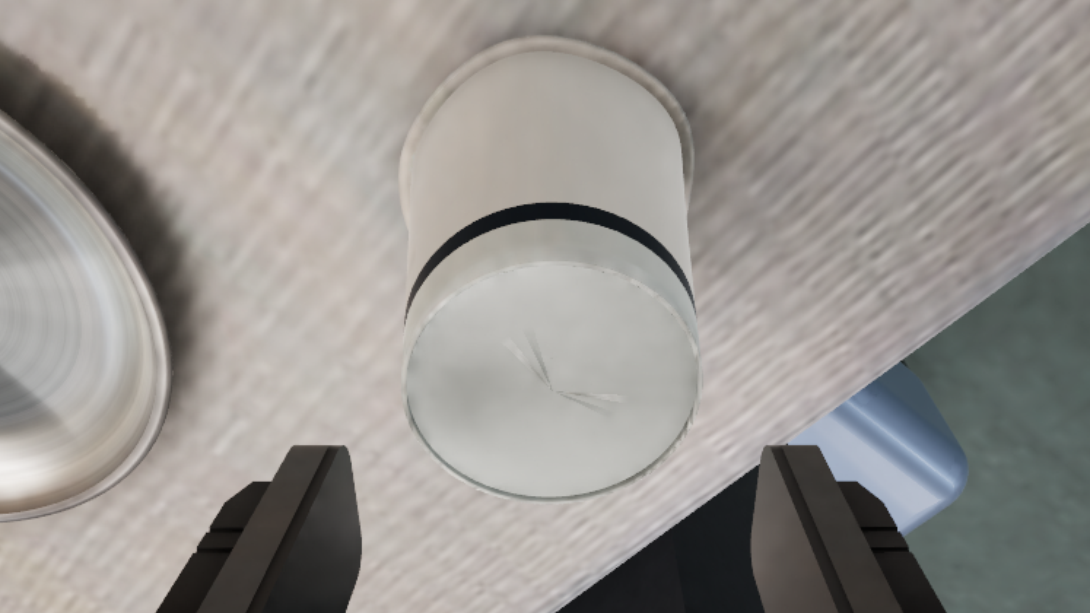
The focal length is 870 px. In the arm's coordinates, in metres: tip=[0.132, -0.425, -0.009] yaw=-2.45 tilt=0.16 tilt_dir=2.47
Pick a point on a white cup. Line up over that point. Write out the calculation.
White cup: pixel (515, 136)
Where the gripper would land: (552, 391)
Offset right in the picture ≈ -0.006 m
Offset up in the picture ≈ 0.029 m
Picture right, in the arm's axes = (cos(yaw), sin(yaw)) = (cos(-2.45), sin(-2.45)) = (-0.770, -0.638)
Picture up, in the arm's axes = (-sin(yaw), cos(yaw)) = (0.638, -0.770)
Move = offset right * picture right + offset up * picture up = -0.006 * (-0.770, -0.638) + 0.029 * (0.638, -0.770) = (0.023, -0.019) m
Goal = tip + move = (0.132, -0.425) + (0.023, -0.019) = (0.155, -0.444) m
Length of the move = sqrt(0.023^2 + (-0.019)^2) = 0.030 m
Lined up already (within 0.02 m)? 0.030 >= 0.02, so no
